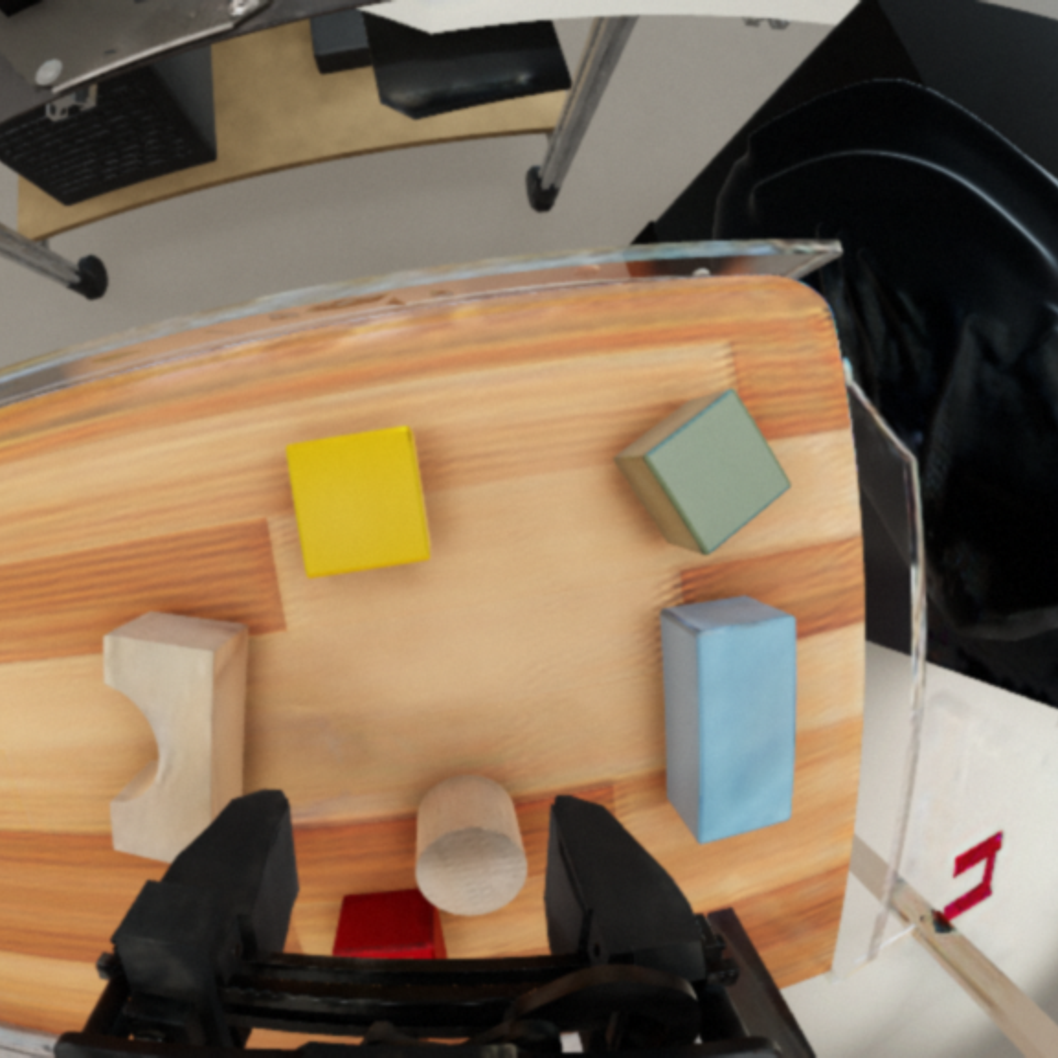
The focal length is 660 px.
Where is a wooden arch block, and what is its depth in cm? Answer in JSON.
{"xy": [179, 667], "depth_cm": 14.7}
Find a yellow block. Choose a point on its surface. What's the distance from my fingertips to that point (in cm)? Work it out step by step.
Where the fingertips would meet: at (420, 844), depth ≈ 12.6 cm
Yellow block: at (333, 487), depth ≈ 14.5 cm
Ahead = object depth - fingertip depth = 14.5 - 12.6 = 1.9 cm
Right of the fingertips ≈ -1.9 cm
Down from the fingertips ≈ -7.4 cm
Total distance = sqrt(ahead^2 + right^2 + down^2) = sqrt(1.9^2 + (-1.9)^2 + (-7.4)^2) = 7.9 cm
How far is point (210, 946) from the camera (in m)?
0.079
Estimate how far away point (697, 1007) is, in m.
0.067
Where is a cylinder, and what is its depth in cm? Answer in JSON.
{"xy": [456, 840], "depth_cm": 15.0}
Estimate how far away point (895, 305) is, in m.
0.251
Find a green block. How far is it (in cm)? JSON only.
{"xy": [722, 471], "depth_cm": 14.3}
